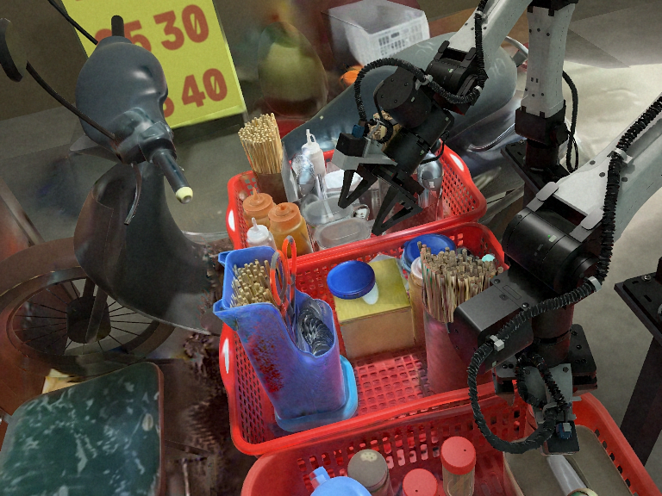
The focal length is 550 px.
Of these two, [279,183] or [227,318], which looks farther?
[279,183]

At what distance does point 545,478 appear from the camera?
2.087ft

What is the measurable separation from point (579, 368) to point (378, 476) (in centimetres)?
27.3

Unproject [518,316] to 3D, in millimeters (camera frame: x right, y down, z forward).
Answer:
(164, 60, 478)

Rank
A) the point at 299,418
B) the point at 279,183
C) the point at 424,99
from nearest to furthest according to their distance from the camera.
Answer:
the point at 424,99 → the point at 299,418 → the point at 279,183

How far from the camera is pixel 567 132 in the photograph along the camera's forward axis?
1.02 meters

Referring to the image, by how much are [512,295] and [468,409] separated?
0.26 m

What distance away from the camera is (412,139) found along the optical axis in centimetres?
80.3

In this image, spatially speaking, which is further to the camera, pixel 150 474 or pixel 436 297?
pixel 150 474

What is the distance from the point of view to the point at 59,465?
44.13 inches

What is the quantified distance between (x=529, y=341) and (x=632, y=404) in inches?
22.72

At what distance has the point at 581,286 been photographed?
0.46 m

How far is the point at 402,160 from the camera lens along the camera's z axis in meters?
0.81

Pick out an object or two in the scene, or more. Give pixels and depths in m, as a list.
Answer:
- red basket (419, 406): 0.707 m
- pale chopsticks (255, 140): 0.998 m
- box (390, 329): 0.883 m

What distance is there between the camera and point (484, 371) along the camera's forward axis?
0.51 m

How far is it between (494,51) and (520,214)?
416 millimetres

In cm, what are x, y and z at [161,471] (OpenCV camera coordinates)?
(-33.7, 44.5, 108.5)

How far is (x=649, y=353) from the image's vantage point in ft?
2.82
